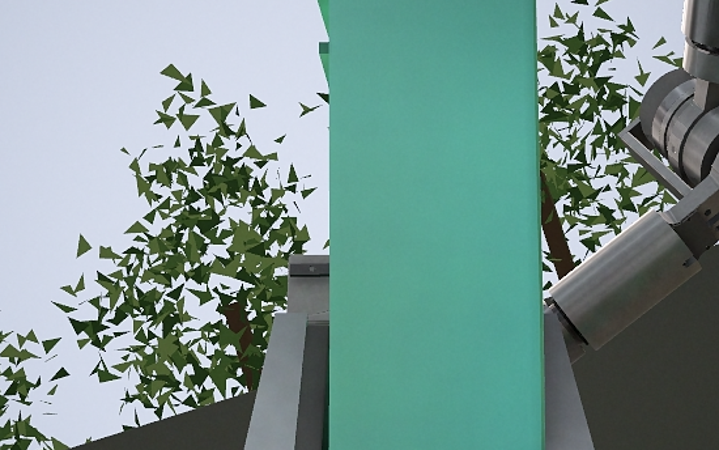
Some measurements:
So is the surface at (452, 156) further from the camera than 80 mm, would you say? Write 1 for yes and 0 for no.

1

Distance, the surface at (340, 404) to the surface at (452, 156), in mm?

30

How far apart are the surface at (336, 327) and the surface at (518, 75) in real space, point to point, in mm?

34

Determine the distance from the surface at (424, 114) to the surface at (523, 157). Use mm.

12

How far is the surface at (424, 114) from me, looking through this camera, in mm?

130

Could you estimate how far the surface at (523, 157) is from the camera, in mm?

129

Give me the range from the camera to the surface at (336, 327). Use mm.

129

